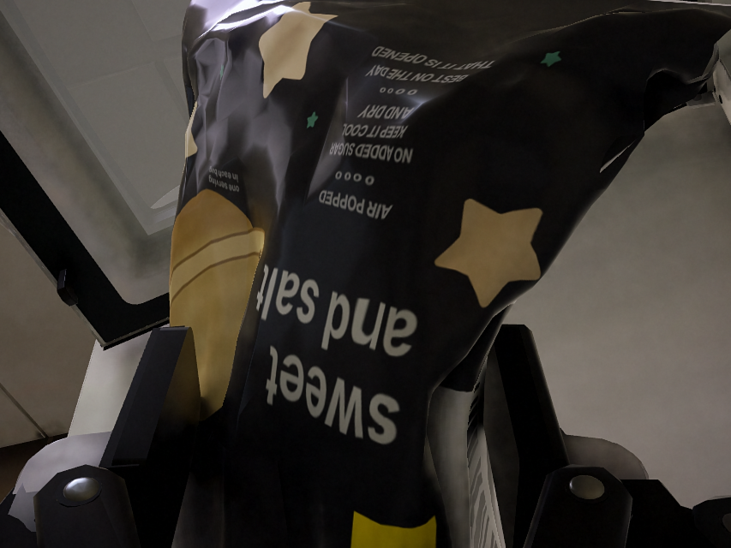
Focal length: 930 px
Question: Is the spot at pixel (578, 93) farther from the camera than the spot at pixel (77, 156)?
A: No B: Yes
Answer: A: No

Question: which is deeper the spot at pixel (401, 50) or the spot at pixel (647, 441)
A: the spot at pixel (647, 441) B: the spot at pixel (401, 50)
Answer: A: the spot at pixel (647, 441)

Question: From this vantage point, how far off is the spot at pixel (577, 506)?
A: 24.0 cm B: 34.2 cm C: 11.8 cm D: 16.8 cm
Answer: C: 11.8 cm

Question: What's the camera depth reading for the spot at pixel (421, 36)?
A: 7.5 cm B: 13.6 cm
Answer: B: 13.6 cm

